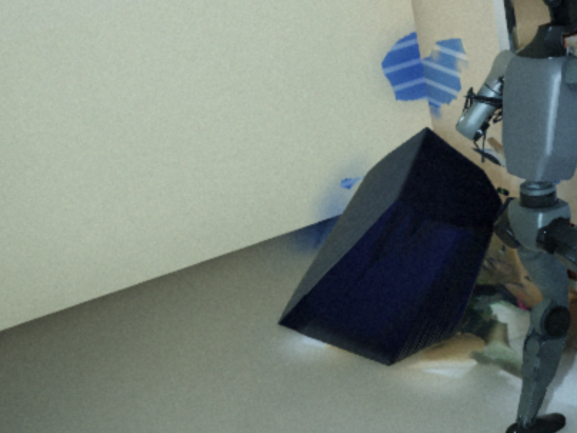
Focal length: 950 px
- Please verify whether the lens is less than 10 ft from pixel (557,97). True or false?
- true
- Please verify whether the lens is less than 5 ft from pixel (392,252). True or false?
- false
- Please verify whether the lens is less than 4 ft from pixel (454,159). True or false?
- false
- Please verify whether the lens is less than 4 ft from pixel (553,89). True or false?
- false
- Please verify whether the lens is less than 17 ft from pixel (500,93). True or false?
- true
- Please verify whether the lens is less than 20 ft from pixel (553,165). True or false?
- true
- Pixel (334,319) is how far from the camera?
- approximately 10.7 ft
